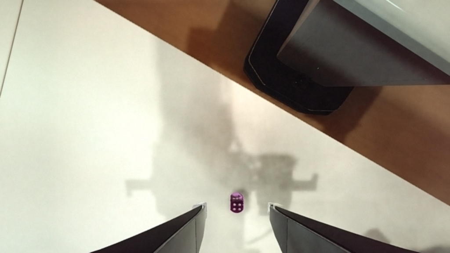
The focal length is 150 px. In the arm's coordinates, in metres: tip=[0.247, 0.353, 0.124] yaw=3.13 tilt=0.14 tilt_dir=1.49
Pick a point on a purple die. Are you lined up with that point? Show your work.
Purple die: pixel (237, 202)
Spot straight below the gripper: (235, 190)
Offset right in the image ≈ 0.002 m
Offset up in the image ≈ -0.003 m
Image right, in the arm's axes = (cos(yaw), sin(yaw)) = (cos(3.13), sin(3.13)) = (-1.000, 0.012)
Image up, in the arm's axes = (-sin(yaw), cos(yaw)) = (-0.012, -1.000)
Move = offset right · image right + offset up · image up = 0.002 · (-1.000, 0.012) + (-0.003) · (-0.012, -1.000) = (-0.002, 0.003) m
Goal = tip + move = (0.247, 0.353) + (-0.002, 0.003) = (0.245, 0.356) m
Length of the move = √((-0.002)² + 0.003²) = 0.004 m
Lined up (within 0.02 m)? 0.004 < 0.02, so yes
